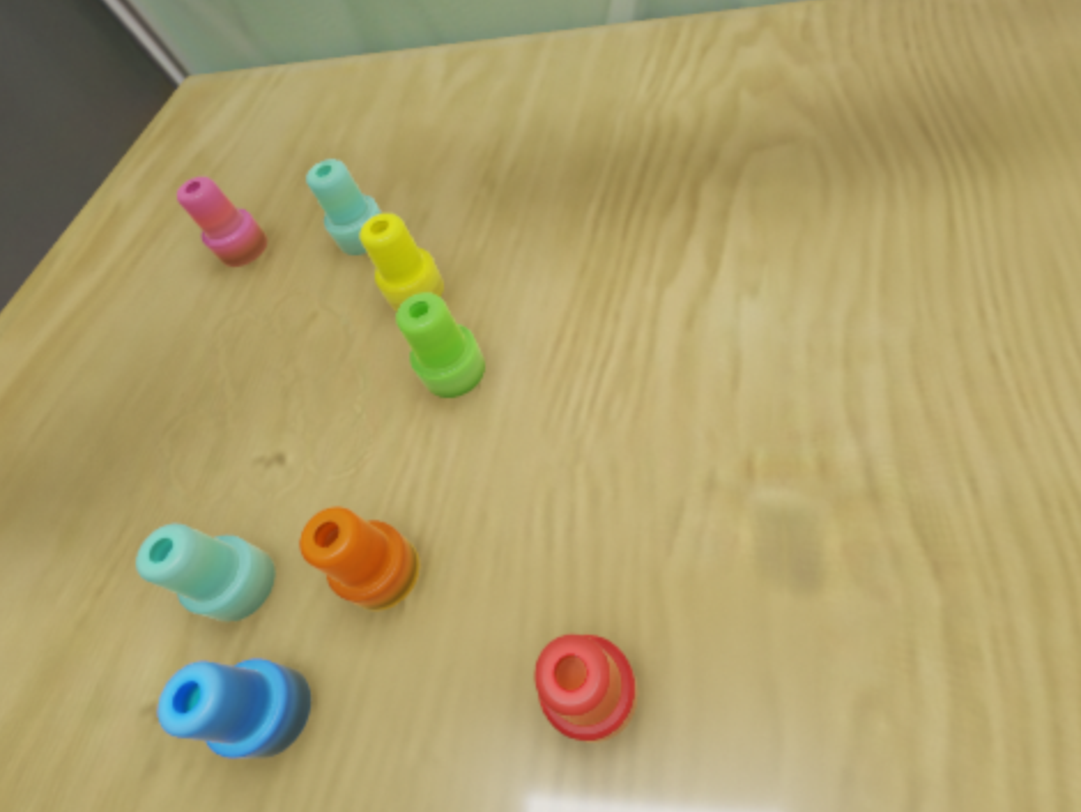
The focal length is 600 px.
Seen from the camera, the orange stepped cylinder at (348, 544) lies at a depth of 7 in.
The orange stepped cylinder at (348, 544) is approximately 1 in in width.
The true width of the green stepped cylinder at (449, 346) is 1 in.
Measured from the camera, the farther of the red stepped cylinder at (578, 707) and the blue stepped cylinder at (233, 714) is the blue stepped cylinder.
